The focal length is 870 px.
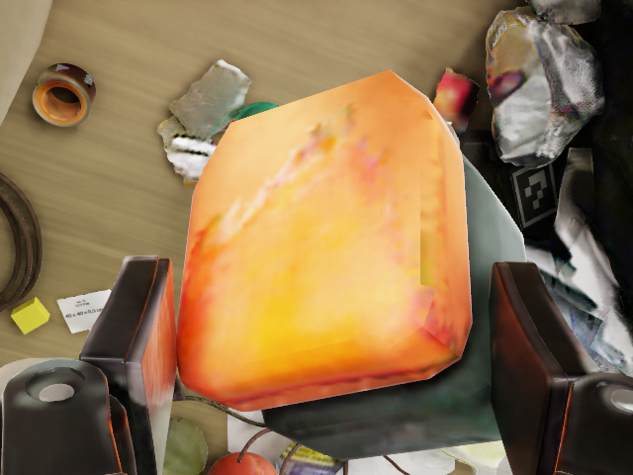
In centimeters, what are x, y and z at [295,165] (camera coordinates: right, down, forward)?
(-0.4, -1.3, 15.2)

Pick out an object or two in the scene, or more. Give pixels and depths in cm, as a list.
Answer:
- hollow cylinder [42,94]: 63.0 cm
- marker tile [531,210]: 68.7 cm
- orange block [298,301]: 13.6 cm
- crumpled grey wrapper [213,107]: 65.8 cm
- coiled cable [3,203]: 71.8 cm
- crumpled bag [529,133]: 62.6 cm

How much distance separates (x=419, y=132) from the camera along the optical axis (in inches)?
5.66

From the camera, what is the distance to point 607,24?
566 mm

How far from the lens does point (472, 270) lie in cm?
14.8

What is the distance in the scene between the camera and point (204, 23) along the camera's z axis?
0.620m

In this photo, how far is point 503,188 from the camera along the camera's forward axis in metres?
0.687

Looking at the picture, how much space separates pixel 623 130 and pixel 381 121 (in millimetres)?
491

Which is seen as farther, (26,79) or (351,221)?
(26,79)

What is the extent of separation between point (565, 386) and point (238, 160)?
2.97 inches

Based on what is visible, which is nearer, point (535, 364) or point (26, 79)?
point (535, 364)

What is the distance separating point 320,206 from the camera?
0.476 feet

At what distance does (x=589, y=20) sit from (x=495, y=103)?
0.083m

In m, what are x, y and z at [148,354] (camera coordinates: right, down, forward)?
(-0.022, 0.015, 0.113)

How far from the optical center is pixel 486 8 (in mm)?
613

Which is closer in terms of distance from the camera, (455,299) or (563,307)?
(455,299)

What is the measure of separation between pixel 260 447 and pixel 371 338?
33.10 inches

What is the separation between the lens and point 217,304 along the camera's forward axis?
14.5 centimetres
